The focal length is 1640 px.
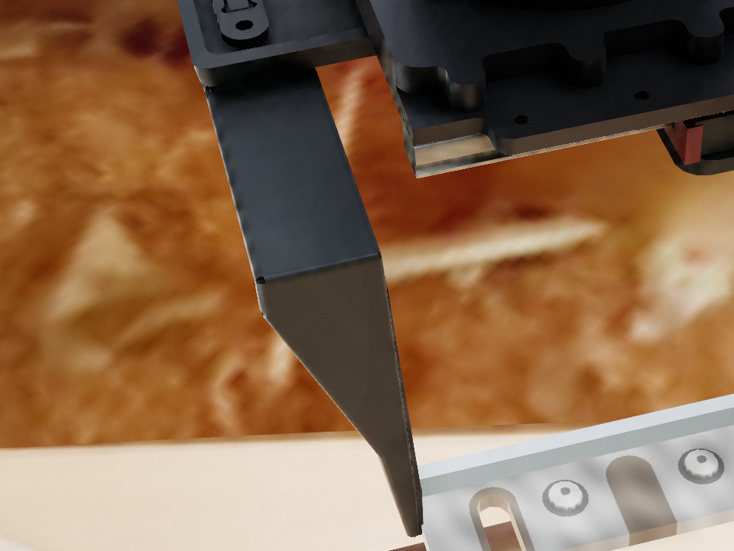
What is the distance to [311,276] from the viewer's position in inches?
10.38

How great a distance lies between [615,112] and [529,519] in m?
0.09

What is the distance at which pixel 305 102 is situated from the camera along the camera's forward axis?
29.4cm

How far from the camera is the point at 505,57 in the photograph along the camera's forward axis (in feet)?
0.86

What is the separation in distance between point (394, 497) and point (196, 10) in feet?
0.33

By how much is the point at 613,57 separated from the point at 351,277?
5.6cm

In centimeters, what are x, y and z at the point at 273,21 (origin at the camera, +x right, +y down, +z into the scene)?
(-1.8, -4.8, 30.7)

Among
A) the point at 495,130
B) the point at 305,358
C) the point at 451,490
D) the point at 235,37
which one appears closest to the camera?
the point at 495,130

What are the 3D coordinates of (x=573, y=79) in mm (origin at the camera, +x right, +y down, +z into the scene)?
(33, -32, 262)

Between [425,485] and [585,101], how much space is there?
3.81 inches

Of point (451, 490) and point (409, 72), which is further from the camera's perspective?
point (451, 490)

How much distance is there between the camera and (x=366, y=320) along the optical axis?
27.3 cm

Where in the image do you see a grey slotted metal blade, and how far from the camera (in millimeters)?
[664, 458], 323 millimeters

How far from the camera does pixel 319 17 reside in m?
0.31

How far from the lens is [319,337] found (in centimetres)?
27.4

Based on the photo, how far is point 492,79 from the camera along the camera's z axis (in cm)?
26.5

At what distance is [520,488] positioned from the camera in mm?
321

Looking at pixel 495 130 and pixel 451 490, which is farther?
pixel 451 490
